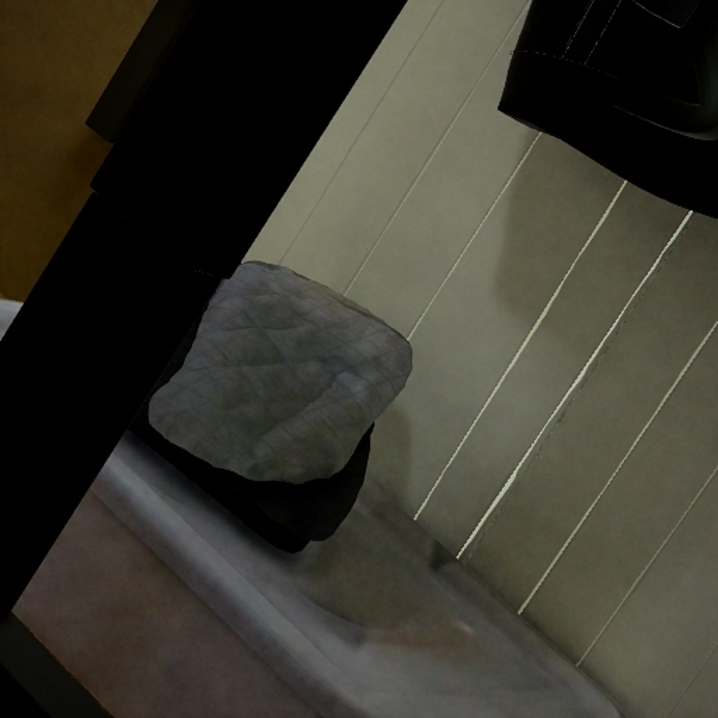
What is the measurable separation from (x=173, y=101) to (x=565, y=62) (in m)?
0.520

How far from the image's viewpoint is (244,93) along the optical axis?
5.342 ft

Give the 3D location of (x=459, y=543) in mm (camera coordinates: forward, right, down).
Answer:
(2260, 88, 161)

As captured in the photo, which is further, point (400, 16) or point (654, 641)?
point (400, 16)

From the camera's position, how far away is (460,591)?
7.178 ft

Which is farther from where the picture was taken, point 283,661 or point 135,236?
point 283,661

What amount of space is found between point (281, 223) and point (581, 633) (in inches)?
19.71

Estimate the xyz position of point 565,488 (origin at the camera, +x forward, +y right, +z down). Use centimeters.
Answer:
(220.6, 17.6, 11.1)

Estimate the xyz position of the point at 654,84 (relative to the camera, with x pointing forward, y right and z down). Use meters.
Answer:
(2.038, 0.233, -0.216)

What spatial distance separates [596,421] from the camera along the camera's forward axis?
2.197m

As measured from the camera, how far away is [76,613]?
6.473 ft

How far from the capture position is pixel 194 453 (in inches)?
78.54

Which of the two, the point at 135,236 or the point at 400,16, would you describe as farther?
the point at 400,16

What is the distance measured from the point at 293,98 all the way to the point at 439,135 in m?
0.720

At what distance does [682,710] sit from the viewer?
2.117m

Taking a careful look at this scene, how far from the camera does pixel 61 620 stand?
6.504 ft

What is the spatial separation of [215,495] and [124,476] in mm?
93

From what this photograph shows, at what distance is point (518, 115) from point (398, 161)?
0.277 meters

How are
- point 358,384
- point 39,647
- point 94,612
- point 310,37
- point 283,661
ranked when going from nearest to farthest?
point 310,37 < point 39,647 < point 283,661 < point 94,612 < point 358,384

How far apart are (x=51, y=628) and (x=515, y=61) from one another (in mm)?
598

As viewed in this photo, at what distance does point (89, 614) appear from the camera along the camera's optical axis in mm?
1965

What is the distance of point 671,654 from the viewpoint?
213.0cm

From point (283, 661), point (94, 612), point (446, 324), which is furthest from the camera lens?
point (446, 324)
